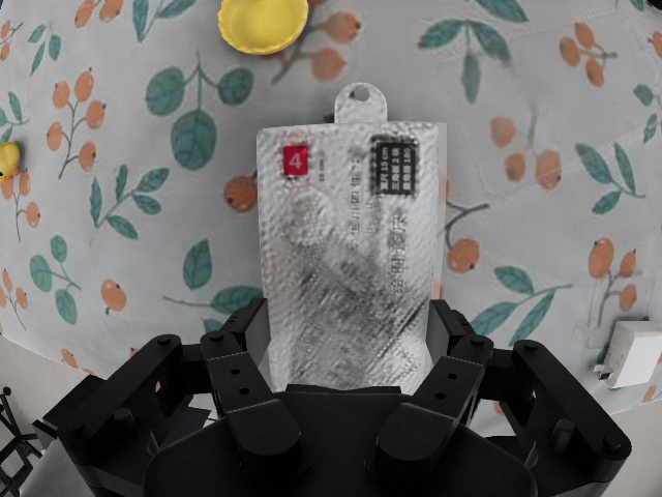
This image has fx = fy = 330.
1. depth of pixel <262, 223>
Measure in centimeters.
13.9
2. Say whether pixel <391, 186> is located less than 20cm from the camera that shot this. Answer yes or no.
yes
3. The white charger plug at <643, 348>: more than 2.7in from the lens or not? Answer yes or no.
yes
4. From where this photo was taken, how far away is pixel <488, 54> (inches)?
6.0
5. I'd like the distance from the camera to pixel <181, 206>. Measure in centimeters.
18.6
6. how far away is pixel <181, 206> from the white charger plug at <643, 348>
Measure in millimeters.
339
